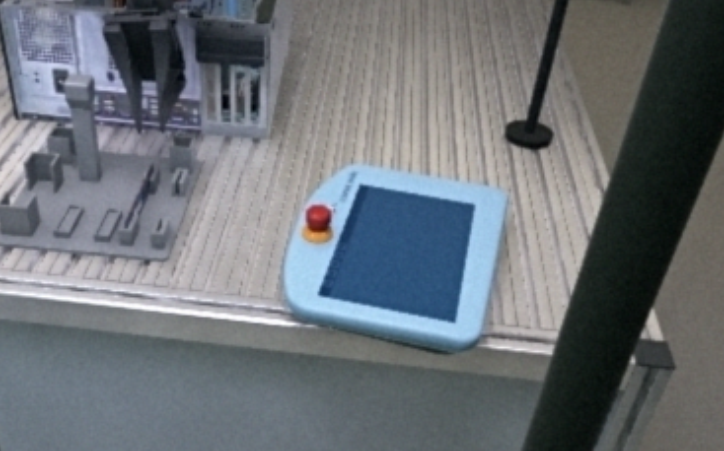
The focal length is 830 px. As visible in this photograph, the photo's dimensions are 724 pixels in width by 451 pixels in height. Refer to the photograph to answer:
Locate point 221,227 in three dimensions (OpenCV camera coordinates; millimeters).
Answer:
(-171, 3, 1007)

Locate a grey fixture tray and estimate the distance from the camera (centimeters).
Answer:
(85, 209), 99.9 centimeters

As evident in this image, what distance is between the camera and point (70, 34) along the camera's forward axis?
110.7 centimetres

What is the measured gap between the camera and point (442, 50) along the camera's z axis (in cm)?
151.1

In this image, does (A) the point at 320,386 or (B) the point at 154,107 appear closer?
(A) the point at 320,386

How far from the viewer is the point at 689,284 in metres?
2.399

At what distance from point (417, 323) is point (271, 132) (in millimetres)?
486

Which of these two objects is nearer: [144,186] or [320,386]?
[320,386]

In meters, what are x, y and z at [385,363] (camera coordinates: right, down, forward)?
(0.025, 0.154, 0.920)

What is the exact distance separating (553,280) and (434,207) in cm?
16.1

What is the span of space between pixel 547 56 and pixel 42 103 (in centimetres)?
70.7

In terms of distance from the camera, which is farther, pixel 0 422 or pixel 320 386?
pixel 0 422

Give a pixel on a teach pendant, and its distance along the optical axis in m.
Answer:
(423, 243), 0.940 m

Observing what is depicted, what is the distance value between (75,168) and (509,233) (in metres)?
0.564

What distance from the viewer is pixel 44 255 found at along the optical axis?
942 millimetres

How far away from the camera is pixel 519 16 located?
1.676 metres

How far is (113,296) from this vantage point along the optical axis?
88.3 centimetres

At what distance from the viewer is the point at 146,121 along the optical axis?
1.179 meters

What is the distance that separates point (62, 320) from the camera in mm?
889
